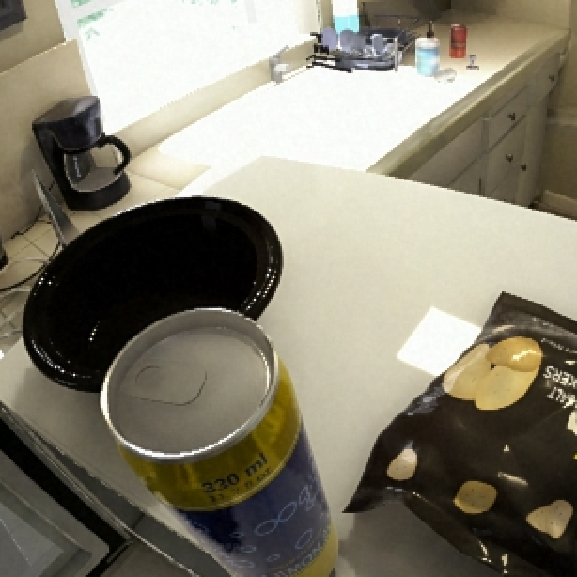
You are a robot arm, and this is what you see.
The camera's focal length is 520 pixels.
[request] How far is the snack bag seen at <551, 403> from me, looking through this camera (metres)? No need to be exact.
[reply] 0.22
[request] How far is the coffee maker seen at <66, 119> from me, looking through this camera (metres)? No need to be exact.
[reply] 0.99
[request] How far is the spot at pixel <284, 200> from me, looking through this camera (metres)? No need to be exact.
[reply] 0.47
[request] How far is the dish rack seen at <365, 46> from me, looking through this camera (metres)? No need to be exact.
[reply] 1.49
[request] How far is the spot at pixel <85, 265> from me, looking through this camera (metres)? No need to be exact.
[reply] 0.37
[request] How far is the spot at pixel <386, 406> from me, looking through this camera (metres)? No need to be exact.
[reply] 0.29
